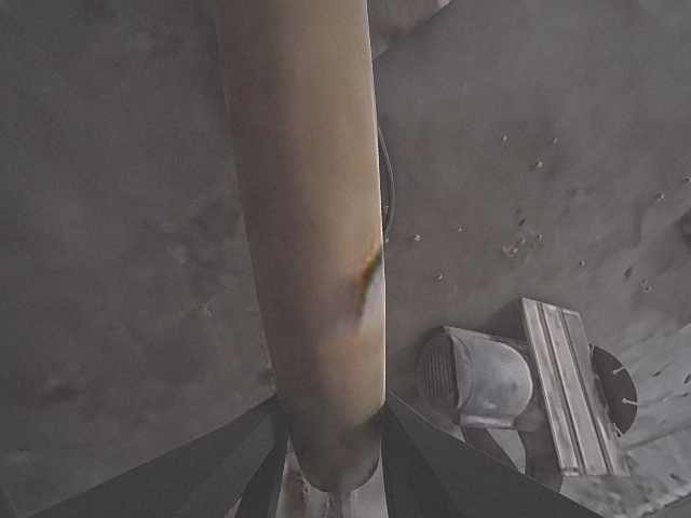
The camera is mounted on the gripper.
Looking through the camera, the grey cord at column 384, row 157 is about 24.3 cm away.
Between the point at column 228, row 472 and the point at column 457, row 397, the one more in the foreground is the point at column 228, row 472.
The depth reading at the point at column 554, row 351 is 34.9 cm.
